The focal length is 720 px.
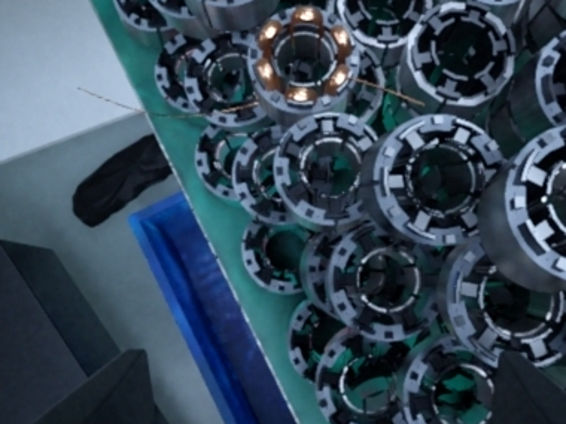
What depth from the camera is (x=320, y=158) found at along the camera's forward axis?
0.872 ft

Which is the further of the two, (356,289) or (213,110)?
(213,110)

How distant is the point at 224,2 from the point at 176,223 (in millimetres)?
944

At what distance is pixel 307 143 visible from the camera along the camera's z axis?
228 millimetres

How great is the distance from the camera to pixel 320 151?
0.808 ft

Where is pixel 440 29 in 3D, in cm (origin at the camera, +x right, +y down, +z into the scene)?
(5.2, -6.1, 23.2)

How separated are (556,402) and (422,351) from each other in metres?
0.137

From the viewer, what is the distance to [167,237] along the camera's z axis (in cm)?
119.5

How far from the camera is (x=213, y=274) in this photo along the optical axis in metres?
1.206

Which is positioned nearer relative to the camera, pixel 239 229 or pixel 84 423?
pixel 84 423

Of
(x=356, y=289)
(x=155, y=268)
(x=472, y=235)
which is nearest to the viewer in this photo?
(x=472, y=235)

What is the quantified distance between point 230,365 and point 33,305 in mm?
341

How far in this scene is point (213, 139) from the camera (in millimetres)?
312

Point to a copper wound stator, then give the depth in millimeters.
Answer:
(282, 31), 233 millimeters

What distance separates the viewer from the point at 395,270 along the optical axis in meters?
0.268

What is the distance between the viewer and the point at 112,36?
1.110 feet

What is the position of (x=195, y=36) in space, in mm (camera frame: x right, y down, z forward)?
(-36, -73, 295)

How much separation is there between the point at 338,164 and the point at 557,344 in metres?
0.145
